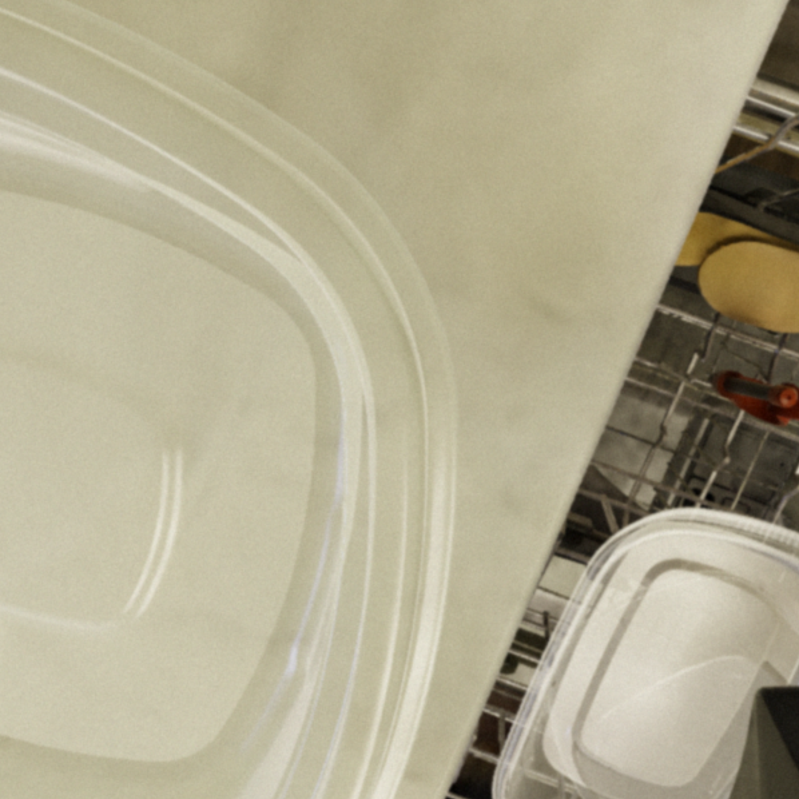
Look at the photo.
- How far does the clear lunch box @ (700, 625) sit to either side of the jaws in centimetres?
= right by 16.0
- How far does the spot at pixel (577, 195) sit to either side of the jaws in centimetres?
= right by 3.6
- How far does the spot at pixel (489, 330) sit to either side of the jaws in centimetres?
= right by 2.1
- From the tips of the fingers, how far forward along the approach axis is the clear lunch box @ (700, 625) in centimetres?
= 28.1
- would 15 cm of forward travel leave the gripper short of the spot at pixel (489, 330)
Yes or no?
= no
- how far do the fingers have to go forward to get to the spot at pixel (577, 195)
Give it in centimetres.
= 8.8
- Robot, how far up or down in your own frame do you need to shift to line up with the spot at pixel (489, 330) in centimetres?
= up by 0.8
